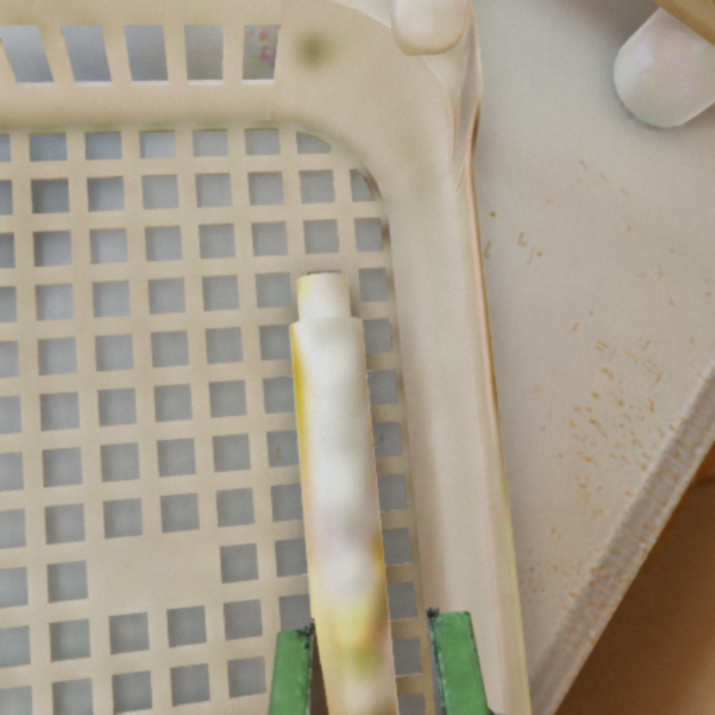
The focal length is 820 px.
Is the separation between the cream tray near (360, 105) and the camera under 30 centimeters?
yes
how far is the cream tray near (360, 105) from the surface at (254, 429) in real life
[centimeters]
approx. 9.1 centimeters
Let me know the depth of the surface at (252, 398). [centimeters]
approx. 21.9 centimeters
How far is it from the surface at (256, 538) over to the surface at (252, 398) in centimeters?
approx. 3.7 centimeters
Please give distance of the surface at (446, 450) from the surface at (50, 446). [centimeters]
approx. 10.1 centimeters
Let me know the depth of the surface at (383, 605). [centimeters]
approx. 20.1 centimeters
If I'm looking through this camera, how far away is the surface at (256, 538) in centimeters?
approx. 21.4 centimeters
